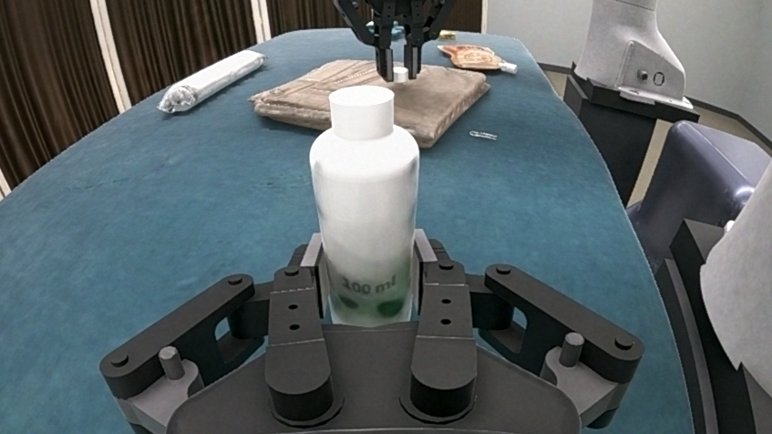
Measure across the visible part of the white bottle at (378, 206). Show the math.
Real size: about 3.4 cm
Edges: (317, 206), (416, 206)
Size in pixels = 416 - 317 = 99 px
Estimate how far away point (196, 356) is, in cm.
8.7
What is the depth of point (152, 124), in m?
0.444
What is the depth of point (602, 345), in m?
0.066
